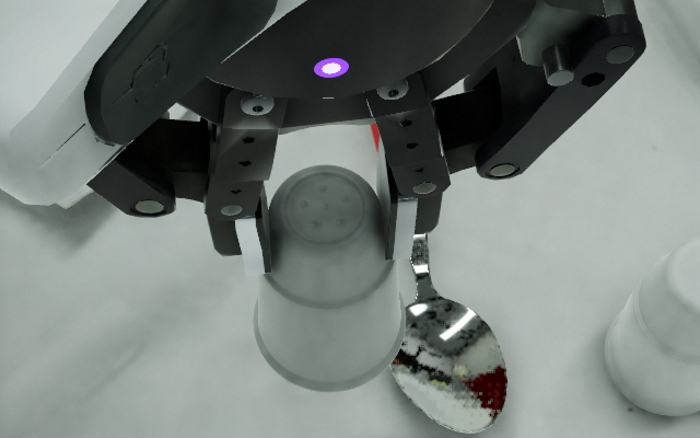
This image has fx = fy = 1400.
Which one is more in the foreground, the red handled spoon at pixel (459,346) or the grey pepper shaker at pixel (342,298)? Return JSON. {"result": "grey pepper shaker"}
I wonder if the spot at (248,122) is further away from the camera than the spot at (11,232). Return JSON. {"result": false}
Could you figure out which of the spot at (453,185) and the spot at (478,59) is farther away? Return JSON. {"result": "spot at (453,185)"}
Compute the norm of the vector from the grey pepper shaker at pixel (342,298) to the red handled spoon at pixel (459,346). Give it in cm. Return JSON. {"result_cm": 12.8}
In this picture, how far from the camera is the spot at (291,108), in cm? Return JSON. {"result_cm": 28.6}
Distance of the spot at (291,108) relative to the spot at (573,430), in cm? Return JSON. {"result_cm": 22.2}
